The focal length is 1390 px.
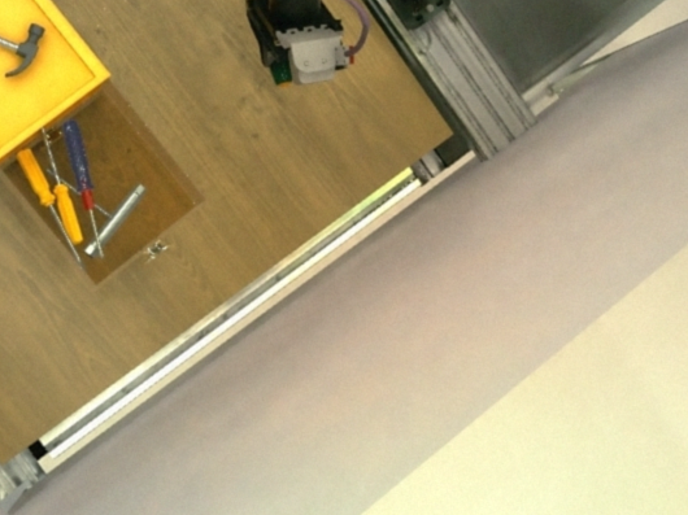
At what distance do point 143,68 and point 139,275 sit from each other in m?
0.256

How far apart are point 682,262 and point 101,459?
1492mm

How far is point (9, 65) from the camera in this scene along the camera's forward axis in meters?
1.527

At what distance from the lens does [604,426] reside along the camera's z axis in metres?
2.667

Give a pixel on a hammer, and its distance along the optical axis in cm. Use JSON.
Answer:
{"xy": [34, 33], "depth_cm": 152.0}

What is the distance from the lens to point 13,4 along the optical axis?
1531 millimetres

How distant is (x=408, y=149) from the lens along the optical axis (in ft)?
5.887

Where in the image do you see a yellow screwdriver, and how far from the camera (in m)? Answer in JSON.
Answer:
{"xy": [47, 199], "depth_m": 1.570}

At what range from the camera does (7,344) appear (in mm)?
1651

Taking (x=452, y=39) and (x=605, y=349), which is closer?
(x=452, y=39)

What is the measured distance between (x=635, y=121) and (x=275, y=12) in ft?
1.386

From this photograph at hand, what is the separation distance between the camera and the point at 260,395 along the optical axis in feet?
4.392

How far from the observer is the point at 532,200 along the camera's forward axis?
1.347 metres

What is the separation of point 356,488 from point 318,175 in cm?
94.1

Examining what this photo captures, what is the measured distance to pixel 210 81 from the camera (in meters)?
1.732

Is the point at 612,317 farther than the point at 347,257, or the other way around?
the point at 612,317

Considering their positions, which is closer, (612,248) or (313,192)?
(612,248)

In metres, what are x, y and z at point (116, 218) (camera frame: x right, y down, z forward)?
(-0.261, -0.045, 1.594)

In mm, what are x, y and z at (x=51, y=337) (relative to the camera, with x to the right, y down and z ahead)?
(-350, 96, 1664)
